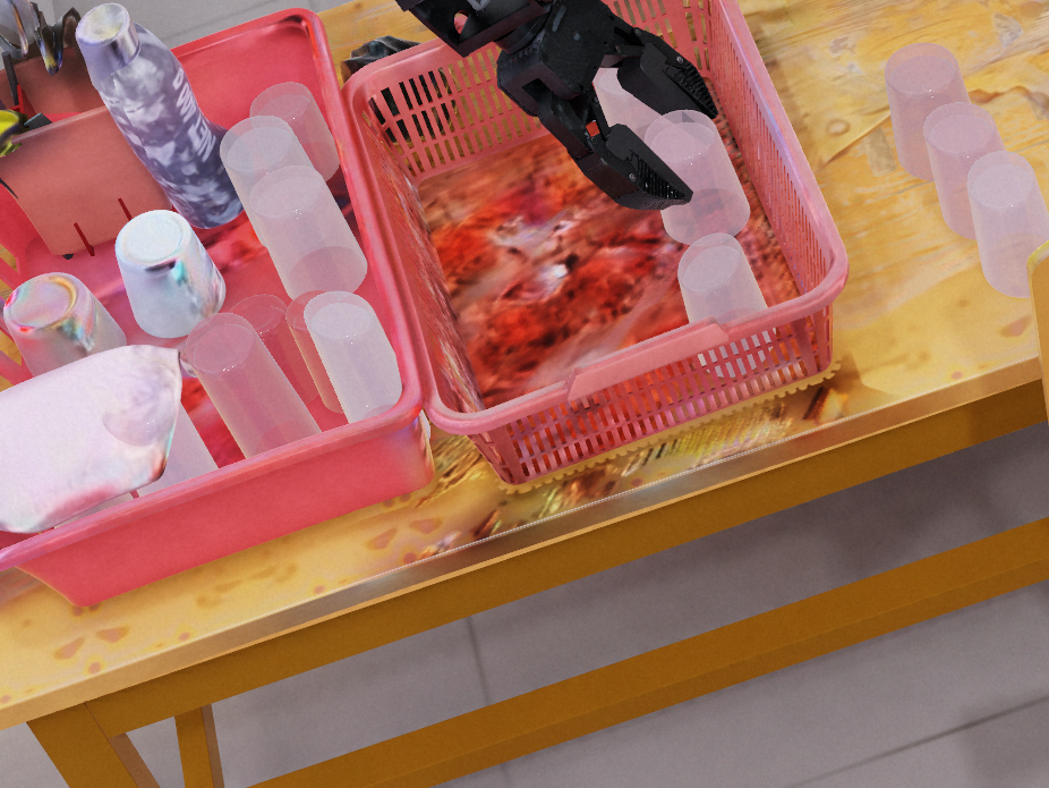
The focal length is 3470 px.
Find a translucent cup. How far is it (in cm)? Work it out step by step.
Position in the image: (240, 373)
Edge pixels: (214, 404), (278, 366)
Apparent span = √((278 − 214)² + (404 − 366)²) = 74 px
Real span ≈ 5.3 cm
Depth = focal length × real span ÷ apparent span = 3470 × 5.3 ÷ 74 = 248.5 cm
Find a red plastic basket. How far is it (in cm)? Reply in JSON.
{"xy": [487, 295], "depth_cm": 258.0}
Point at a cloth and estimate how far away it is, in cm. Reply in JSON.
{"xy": [74, 446], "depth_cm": 239.6}
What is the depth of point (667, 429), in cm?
244.6
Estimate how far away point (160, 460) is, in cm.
239.2
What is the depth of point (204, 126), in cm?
263.6
